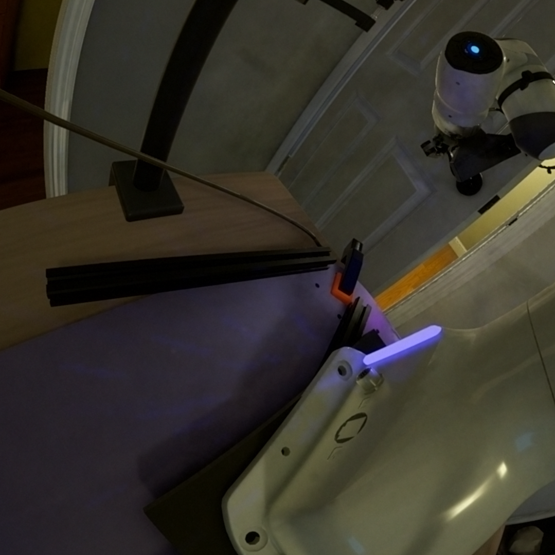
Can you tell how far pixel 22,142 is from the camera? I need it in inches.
38.2
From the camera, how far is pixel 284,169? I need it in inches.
51.1
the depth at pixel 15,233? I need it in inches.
6.5
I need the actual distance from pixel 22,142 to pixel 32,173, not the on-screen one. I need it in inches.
11.5
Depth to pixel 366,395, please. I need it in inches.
6.5
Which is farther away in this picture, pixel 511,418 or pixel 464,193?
pixel 464,193
